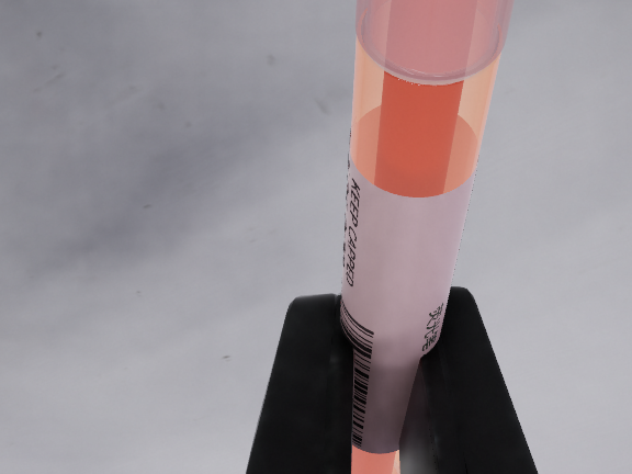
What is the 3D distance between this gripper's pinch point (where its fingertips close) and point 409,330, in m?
0.025

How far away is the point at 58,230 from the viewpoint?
0.950 ft

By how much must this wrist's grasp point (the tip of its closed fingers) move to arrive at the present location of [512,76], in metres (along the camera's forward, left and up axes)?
(0.131, -0.042, 0.056)

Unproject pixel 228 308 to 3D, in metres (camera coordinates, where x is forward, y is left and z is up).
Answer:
(0.319, 0.029, -0.024)

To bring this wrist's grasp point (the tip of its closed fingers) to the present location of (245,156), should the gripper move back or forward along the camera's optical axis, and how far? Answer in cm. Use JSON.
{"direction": "forward", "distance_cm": 15.3}

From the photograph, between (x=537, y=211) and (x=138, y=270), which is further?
(x=138, y=270)

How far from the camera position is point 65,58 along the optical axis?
240 mm

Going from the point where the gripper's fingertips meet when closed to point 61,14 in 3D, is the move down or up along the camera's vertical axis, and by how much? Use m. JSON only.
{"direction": "up", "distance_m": 0.069}

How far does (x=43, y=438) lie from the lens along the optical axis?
0.385 meters

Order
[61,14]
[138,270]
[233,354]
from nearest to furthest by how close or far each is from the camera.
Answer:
[61,14]
[138,270]
[233,354]

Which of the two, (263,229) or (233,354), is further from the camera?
(233,354)

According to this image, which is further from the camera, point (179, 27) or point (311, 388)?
point (179, 27)

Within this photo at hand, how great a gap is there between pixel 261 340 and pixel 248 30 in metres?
0.131

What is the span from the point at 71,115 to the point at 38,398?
0.147m

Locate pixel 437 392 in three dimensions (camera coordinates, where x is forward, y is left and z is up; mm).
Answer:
(91, -11, -15)

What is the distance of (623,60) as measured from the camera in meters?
0.239

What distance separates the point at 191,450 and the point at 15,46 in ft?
0.672

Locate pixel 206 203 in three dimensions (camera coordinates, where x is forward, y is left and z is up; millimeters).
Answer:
(280, 32, 10)

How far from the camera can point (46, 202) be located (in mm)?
280

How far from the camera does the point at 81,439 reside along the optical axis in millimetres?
386

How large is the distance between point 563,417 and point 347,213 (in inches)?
12.21

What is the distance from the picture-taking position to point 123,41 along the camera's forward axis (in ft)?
0.774

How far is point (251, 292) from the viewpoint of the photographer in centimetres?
31.2

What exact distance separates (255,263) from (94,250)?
49 mm

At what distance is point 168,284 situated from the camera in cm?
30.9

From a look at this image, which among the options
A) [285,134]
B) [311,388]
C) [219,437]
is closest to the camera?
[311,388]

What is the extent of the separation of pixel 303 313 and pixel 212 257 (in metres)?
0.204
